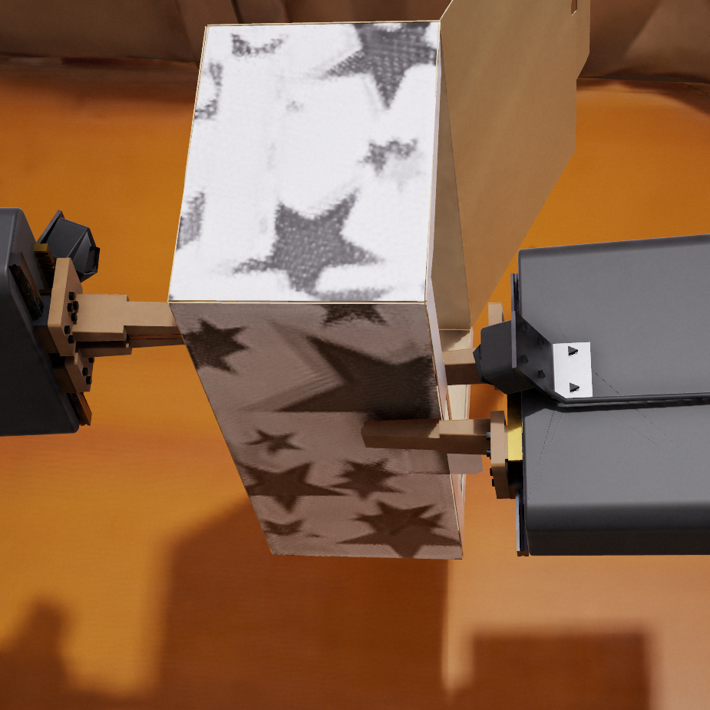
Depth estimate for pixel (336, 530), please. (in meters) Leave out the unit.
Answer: 0.888
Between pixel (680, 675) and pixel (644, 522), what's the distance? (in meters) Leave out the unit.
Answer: 0.367
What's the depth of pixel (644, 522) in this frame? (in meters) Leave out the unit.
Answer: 0.709
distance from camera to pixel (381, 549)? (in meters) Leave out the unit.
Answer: 0.907
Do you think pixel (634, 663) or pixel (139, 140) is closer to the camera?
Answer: pixel (634, 663)
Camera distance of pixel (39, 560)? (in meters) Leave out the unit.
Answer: 1.121
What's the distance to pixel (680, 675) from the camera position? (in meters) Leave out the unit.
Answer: 1.043
